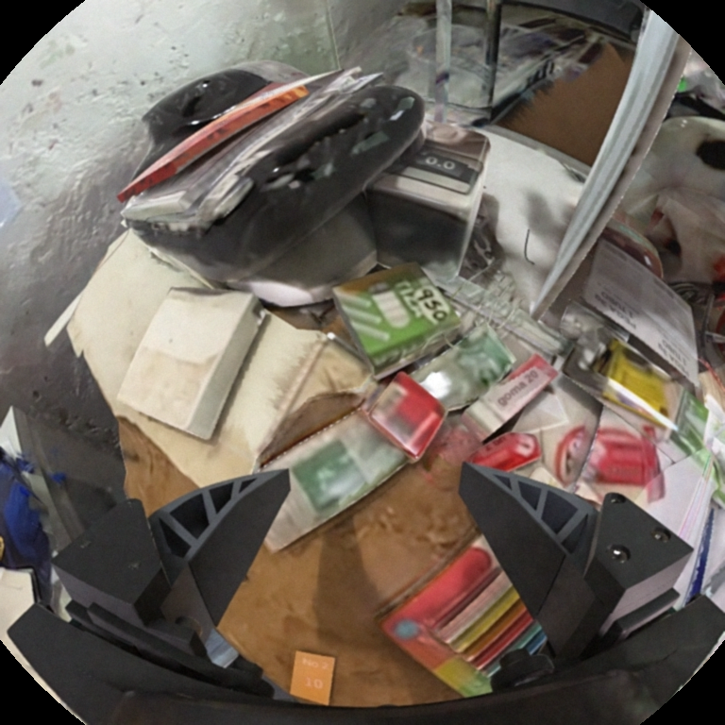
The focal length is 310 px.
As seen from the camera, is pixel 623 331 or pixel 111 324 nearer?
pixel 623 331

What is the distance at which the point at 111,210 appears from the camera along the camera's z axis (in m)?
0.402

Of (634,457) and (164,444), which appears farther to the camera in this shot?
(164,444)

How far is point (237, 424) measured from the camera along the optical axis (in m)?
0.199

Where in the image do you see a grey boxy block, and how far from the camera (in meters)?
[411,221], 0.195 meters

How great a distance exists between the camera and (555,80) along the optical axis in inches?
10.35

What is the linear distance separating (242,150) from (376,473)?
228mm

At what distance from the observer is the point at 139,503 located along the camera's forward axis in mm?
60

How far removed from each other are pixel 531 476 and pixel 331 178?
0.714 feet

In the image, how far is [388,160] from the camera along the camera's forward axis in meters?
0.185

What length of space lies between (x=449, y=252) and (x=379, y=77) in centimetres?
18.2

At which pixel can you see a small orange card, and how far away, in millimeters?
(313, 682), 124 millimeters

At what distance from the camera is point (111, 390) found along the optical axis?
0.711 feet

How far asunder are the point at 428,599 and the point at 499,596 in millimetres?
41

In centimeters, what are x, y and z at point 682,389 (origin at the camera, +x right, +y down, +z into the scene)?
(24.2, 2.0, 14.8)

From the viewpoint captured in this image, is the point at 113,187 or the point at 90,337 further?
the point at 113,187

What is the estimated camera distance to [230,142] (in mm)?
182

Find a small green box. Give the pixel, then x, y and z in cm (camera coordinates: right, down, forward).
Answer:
(399, 317), at (2.5, -2.9, 20.5)

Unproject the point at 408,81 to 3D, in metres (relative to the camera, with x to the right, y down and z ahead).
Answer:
(0.088, -0.541, 0.431)

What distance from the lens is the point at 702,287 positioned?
189 mm

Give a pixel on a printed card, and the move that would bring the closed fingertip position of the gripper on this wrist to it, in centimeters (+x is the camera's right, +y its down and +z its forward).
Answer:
[641,305], offset (21.7, -9.3, 5.7)

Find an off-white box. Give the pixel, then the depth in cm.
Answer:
[188, 362], 19.1 cm
